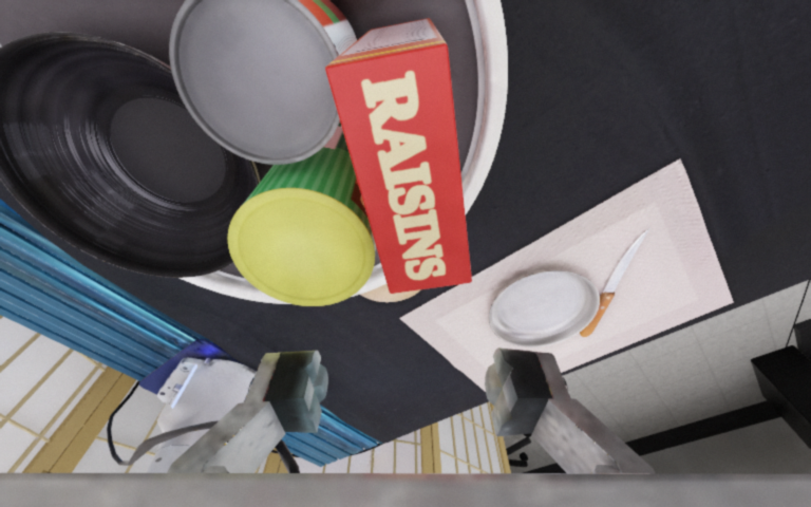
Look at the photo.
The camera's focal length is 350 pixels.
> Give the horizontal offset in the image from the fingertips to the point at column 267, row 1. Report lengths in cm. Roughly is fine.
left 5
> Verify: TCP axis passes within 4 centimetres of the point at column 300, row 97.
no
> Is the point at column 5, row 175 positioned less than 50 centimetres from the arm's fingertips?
yes
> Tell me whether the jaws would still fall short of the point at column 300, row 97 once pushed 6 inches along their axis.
no
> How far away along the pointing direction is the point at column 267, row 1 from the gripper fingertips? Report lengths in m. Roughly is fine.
0.08
